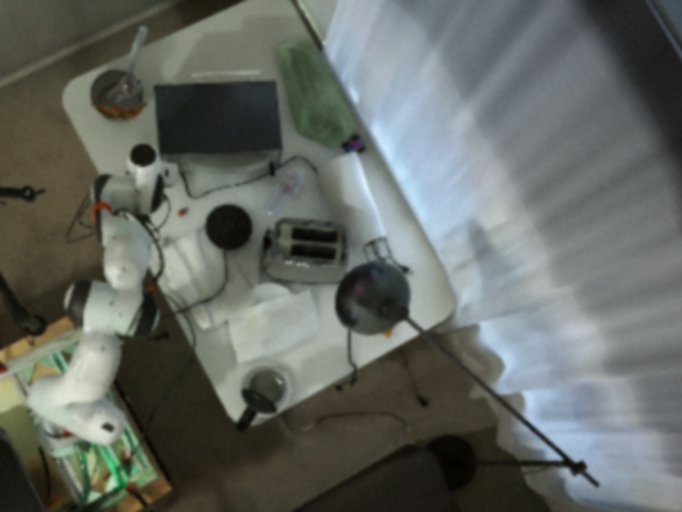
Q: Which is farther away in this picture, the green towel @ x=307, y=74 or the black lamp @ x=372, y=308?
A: The green towel.
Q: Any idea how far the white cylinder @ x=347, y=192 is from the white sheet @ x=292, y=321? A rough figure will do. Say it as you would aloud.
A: Forty-two centimetres.
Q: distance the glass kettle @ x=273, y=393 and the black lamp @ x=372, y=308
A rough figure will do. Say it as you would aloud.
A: Sixty-four centimetres.
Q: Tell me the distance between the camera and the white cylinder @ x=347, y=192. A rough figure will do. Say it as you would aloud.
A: Two hundred eighty-nine centimetres.
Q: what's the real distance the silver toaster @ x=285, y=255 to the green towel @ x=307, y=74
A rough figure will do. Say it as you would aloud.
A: Sixty-three centimetres.
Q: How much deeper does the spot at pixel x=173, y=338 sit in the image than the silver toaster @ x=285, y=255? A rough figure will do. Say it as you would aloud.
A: Eighty-three centimetres.
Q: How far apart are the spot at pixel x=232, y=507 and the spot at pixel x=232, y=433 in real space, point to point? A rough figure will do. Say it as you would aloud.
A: Twenty-seven centimetres.
